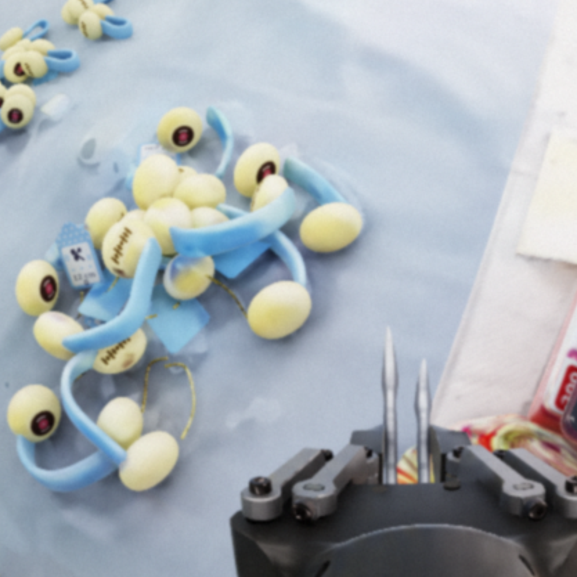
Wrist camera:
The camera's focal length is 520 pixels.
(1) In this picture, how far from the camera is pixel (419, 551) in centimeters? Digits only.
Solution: 7.8
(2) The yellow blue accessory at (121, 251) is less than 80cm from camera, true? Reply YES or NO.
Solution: YES.
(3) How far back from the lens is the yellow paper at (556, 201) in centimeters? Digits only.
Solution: 39.2
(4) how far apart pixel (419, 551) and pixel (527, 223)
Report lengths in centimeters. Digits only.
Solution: 36.5
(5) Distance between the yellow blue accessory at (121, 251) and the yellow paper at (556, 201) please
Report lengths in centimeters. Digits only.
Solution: 35.0
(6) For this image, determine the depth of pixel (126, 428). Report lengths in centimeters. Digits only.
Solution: 32.8
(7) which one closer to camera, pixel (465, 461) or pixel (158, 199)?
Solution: pixel (465, 461)
